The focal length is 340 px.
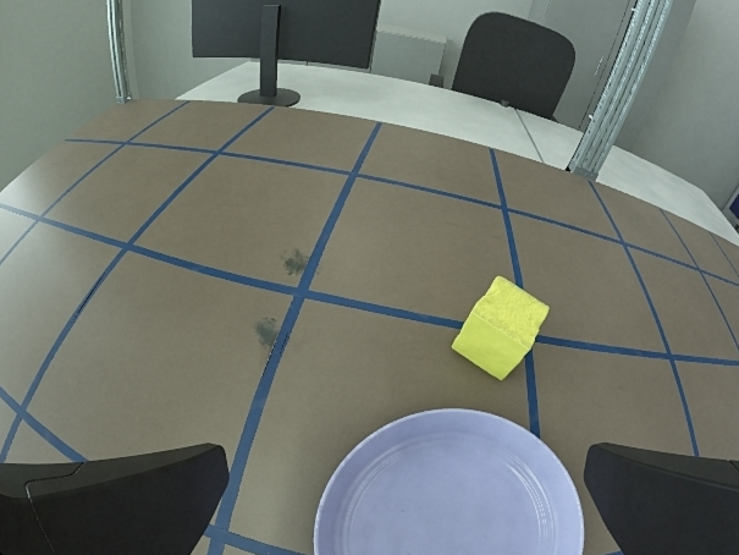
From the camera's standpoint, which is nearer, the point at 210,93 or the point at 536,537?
the point at 536,537

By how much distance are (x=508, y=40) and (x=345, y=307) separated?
1259 millimetres

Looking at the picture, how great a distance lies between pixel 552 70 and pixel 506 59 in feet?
0.648

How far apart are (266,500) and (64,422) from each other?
207 mm

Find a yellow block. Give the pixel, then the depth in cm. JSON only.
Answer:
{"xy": [509, 328], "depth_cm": 26.6}

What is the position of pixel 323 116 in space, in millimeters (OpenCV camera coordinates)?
(-102, -330, 651)

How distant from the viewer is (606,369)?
31.0 centimetres

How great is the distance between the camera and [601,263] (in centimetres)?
43.8

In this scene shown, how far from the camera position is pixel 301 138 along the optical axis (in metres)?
0.572

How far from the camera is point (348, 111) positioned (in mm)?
909

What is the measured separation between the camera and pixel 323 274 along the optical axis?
1.196 feet

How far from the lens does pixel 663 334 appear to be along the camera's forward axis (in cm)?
35.1

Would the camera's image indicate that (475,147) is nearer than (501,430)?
No

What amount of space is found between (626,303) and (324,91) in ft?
3.470

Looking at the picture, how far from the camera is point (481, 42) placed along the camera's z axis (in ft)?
3.403

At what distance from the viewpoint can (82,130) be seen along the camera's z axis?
56.9 cm

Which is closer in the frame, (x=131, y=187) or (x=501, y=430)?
(x=501, y=430)

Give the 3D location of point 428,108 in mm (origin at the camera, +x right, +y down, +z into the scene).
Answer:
(185, -558, 1020)
